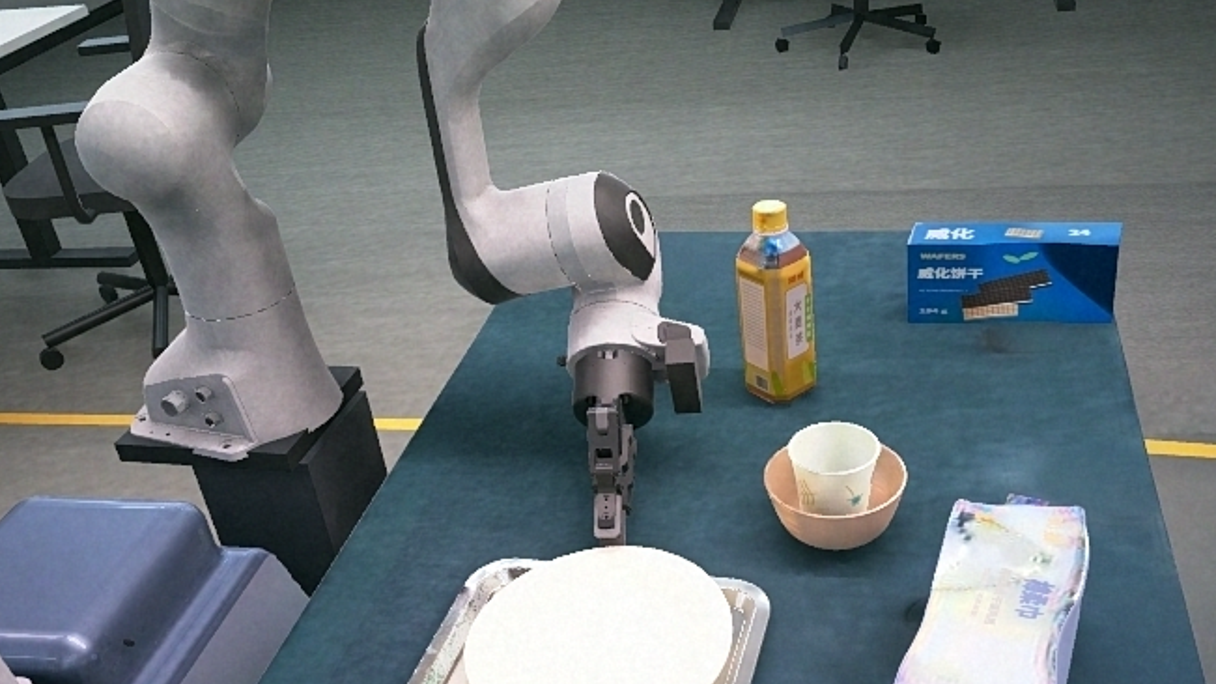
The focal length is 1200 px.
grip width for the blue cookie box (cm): 10.7
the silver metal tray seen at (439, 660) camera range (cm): 94.6
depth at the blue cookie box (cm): 130.9
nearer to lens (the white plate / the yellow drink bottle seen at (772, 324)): white plate
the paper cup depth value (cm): 97.8
